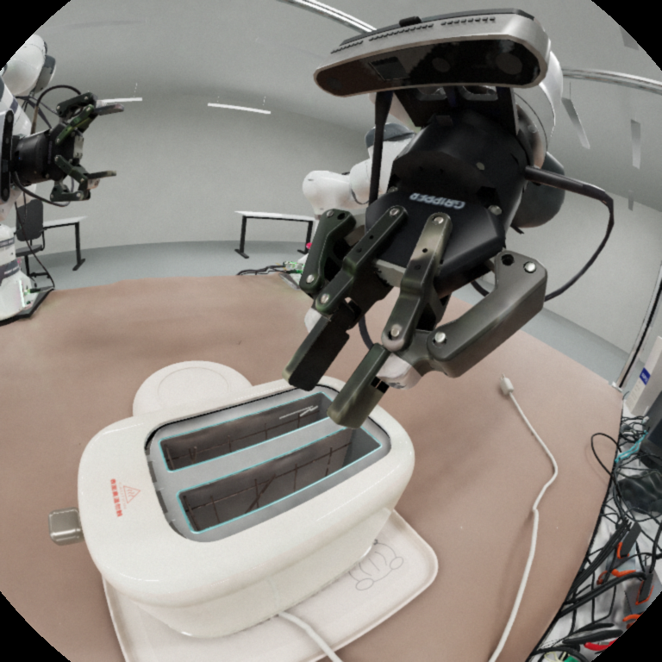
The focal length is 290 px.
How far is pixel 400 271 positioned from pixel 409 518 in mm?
291

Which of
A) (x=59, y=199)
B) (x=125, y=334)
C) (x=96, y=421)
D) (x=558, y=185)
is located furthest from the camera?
(x=125, y=334)

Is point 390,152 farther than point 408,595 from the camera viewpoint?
Yes

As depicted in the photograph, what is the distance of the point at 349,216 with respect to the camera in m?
0.160

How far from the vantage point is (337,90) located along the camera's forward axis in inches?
4.80

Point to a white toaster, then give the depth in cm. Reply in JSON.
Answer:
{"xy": [271, 507], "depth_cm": 12.9}

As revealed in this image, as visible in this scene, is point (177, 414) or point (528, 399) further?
point (528, 399)

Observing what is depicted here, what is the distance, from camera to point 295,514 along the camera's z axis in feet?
0.404

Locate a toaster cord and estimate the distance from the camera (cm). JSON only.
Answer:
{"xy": [509, 389], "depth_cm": 53.3}

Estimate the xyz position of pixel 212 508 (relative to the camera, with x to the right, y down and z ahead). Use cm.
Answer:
(-7.5, 11.3, 15.0)

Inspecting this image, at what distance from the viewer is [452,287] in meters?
0.125

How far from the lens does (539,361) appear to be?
74.8cm

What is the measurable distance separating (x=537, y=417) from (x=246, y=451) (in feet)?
1.936

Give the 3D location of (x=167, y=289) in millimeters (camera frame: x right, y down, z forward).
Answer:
(-508, -130, 799)

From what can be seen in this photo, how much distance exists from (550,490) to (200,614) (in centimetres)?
47.2

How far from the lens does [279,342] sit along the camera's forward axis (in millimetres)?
613

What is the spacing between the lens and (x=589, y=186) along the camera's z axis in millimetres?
94

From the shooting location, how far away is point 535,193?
20.6cm

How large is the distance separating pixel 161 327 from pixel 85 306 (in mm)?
304
